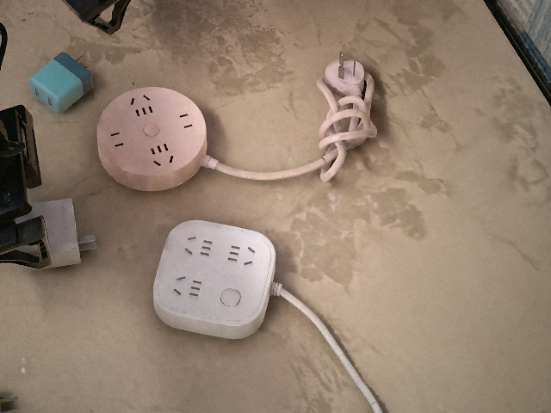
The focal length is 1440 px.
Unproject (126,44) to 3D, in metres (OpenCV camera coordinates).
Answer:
(-0.147, -0.159, 1.417)

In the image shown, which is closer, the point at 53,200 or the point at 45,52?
the point at 53,200

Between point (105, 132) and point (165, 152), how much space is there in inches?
2.36

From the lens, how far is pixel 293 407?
121.5cm

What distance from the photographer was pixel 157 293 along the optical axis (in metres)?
1.234

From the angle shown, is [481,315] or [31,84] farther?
[31,84]

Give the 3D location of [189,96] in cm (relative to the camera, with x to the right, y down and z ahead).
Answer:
(-8.2, -10.5, 138.5)

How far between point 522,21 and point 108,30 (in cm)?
42.7

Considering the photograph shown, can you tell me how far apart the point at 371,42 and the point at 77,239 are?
1.205 feet

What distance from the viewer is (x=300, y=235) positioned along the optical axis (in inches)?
51.43

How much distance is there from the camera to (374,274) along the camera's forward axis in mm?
1287

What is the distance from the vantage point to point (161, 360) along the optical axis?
1.233m

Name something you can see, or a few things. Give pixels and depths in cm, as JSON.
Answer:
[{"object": "white square power strip", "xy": [229, 305], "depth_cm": 123.0}, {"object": "pink round power strip", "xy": [153, 124], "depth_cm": 132.8}, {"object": "power strip cord", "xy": [277, 174], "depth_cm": 131.8}, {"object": "bundled pink power cord", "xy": [342, 73], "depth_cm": 136.6}, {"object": "blue plug", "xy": [65, 83], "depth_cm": 135.6}, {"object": "white power cord", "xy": [361, 386], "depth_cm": 122.0}]

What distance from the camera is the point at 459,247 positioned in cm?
130.6

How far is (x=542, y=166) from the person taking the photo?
4.452 feet

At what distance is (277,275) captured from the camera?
128.3 cm

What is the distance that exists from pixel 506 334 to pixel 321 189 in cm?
21.7

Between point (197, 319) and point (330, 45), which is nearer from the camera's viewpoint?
point (197, 319)
